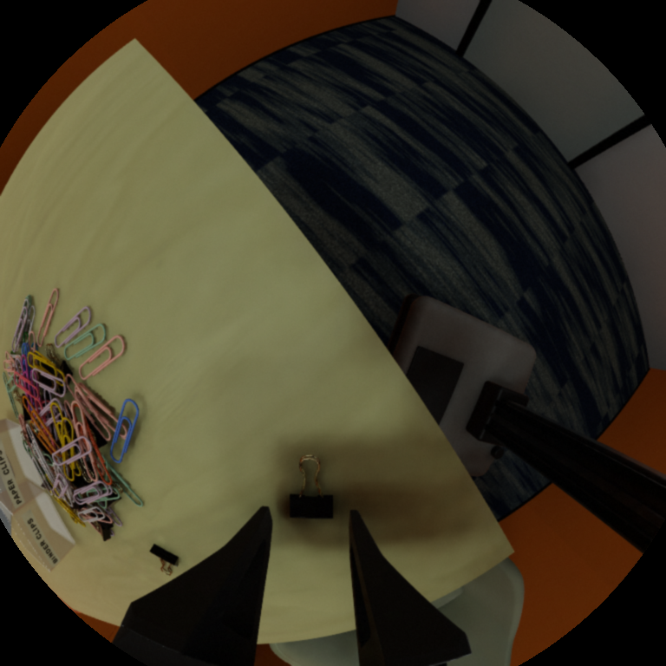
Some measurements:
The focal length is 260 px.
> Estimate the camera's range to the spot at 80,238. Reply in plain English.
The camera's distance to the spot at 80,238 comes out to 0.100 m.
> Between the loose paper clip at 105,362 and the binder clip at 319,503, how far is it? Reply in plain English.
A string stretched from the binder clip at 319,503 to the loose paper clip at 105,362 would measure 0.130 m.
> What depth would a depth sensor at the camera report for the loose paper clip at 105,362? Reply in plain English.
The z-distance from the camera to the loose paper clip at 105,362 is 0.101 m.
> Please tell me whether the spot at 459,354 or the binder clip at 319,503 is farther from the camera. Reply in plain English.
Of the spot at 459,354 and the binder clip at 319,503, the more remote from the camera is the spot at 459,354.
> I want to know how far the spot at 459,354 is from the spot at 80,238. Reply in plain English.
Taking depth into account, the spot at 459,354 and the spot at 80,238 are 0.753 m apart.
